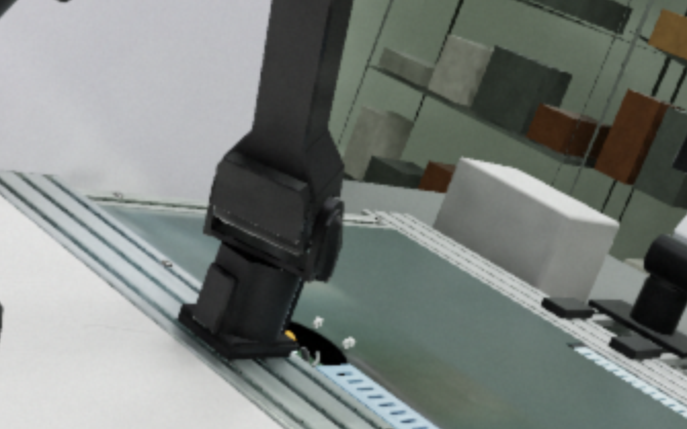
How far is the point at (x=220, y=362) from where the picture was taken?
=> 76.4 cm
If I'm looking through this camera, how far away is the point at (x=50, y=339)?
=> 70.6 cm
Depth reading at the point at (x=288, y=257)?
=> 77.6 cm
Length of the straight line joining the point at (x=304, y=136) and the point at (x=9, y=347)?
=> 21.7 cm
